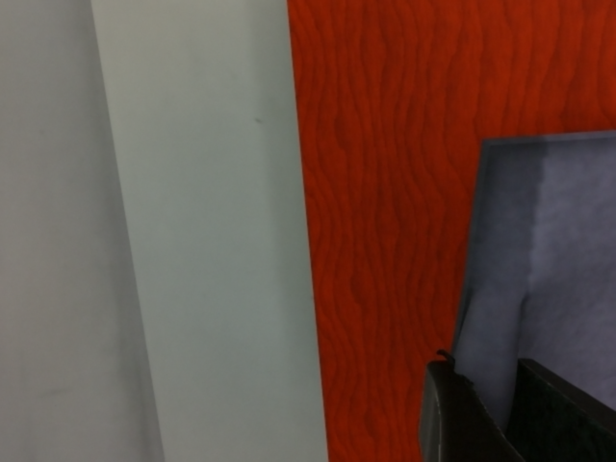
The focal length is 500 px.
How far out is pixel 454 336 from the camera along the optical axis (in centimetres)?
12.0

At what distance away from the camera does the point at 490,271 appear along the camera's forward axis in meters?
0.113

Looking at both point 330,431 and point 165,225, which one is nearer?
point 330,431

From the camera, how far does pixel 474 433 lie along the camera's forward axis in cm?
8.2

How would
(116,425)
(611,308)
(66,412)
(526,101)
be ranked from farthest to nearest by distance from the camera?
(116,425) > (66,412) > (526,101) > (611,308)

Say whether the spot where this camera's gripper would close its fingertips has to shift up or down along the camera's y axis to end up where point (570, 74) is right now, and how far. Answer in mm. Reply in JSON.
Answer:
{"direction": "up", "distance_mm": 85}

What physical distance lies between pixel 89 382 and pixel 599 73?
1.210 ft

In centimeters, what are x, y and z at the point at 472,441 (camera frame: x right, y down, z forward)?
(2.6, 3.4, 8.0)

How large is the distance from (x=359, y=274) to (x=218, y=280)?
167 mm

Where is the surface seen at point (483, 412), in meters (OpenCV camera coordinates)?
(0.031, 0.032, 0.089)

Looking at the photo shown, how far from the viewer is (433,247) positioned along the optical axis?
184 millimetres

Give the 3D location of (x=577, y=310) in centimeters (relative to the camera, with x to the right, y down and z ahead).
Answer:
(6.8, 2.0, 12.6)

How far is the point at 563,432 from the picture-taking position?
0.092 metres

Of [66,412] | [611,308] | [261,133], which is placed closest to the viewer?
[611,308]

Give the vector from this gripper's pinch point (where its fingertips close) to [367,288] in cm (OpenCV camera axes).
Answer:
(-1.6, -1.4, 8.5)

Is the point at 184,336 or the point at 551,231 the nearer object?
the point at 551,231

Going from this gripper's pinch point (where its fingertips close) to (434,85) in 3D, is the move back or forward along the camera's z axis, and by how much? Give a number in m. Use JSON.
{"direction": "forward", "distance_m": 0.052}

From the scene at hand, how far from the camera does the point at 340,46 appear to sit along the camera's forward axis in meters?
0.181

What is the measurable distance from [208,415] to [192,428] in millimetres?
26

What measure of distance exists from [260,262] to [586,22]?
0.227 meters

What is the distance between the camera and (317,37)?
0.605ft

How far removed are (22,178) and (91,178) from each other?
0.166 feet

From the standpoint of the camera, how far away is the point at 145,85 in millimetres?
331

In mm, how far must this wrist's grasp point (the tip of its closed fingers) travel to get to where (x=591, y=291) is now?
40

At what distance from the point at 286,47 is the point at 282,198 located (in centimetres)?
8.6

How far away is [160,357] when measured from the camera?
39.9cm

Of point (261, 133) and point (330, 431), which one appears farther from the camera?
point (261, 133)
